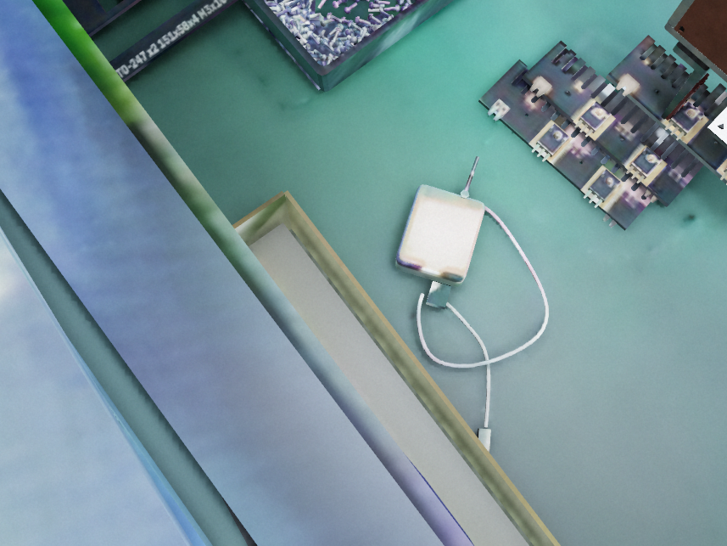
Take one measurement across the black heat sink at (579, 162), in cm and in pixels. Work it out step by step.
Real size ≈ 15.3 cm
Opposite edges: (497, 80), (635, 218)
Size in pixels = √((635 − 497)² + (218 − 80)²) = 195 px
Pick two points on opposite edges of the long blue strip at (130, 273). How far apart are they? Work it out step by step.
Real size ≈ 4.6 cm
Opposite edges: (86, 308), (199, 222)
Size in pixels = √((199 − 86)² + (308 − 222)²) = 142 px
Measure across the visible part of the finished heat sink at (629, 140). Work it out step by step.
Real size ≈ 15.2 cm
Opposite edges: (538, 60), (683, 188)
Size in pixels = √((683 − 538)² + (188 − 60)²) = 193 px
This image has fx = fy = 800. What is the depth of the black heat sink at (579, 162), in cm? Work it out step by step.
Depth = focal length × real size ÷ size in pixels = 800 × 15.3 ÷ 195 = 62.8 cm
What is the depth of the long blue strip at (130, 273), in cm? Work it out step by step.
Depth = focal length × real size ÷ size in pixels = 800 × 4.6 ÷ 142 = 25.9 cm
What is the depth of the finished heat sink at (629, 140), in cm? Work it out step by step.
Depth = focal length × real size ÷ size in pixels = 800 × 15.2 ÷ 193 = 63.0 cm
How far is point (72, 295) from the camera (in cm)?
27.7
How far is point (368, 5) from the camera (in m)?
0.644
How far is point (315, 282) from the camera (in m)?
0.548
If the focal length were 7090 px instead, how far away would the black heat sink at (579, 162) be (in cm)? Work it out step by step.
Depth = focal length × real size ÷ size in pixels = 7090 × 15.3 ÷ 195 = 556.3 cm
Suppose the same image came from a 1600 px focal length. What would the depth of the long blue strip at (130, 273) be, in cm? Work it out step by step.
Depth = focal length × real size ÷ size in pixels = 1600 × 4.6 ÷ 142 = 51.8 cm
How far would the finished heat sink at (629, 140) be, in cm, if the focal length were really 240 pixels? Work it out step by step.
Depth = focal length × real size ÷ size in pixels = 240 × 15.2 ÷ 193 = 18.9 cm
